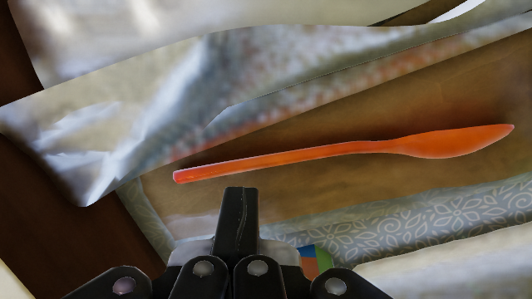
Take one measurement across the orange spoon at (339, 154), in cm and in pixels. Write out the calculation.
Physical size ≈ 14.8 cm
Opposite edges: (172, 172), (503, 137)
Size in the image = √((503 − 172)² + (172 − 137)²) = 333 px
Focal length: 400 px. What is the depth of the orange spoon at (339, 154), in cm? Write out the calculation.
Distance from the camera = focal length × physical size ÷ size in the image = 400 × 14.8 ÷ 333 = 17.8 cm
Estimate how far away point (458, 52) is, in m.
0.162
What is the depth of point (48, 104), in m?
0.138
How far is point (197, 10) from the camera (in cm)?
15.7
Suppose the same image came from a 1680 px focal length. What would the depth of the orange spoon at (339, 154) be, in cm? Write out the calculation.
Distance from the camera = focal length × physical size ÷ size in the image = 1680 × 14.8 ÷ 333 = 74.7 cm
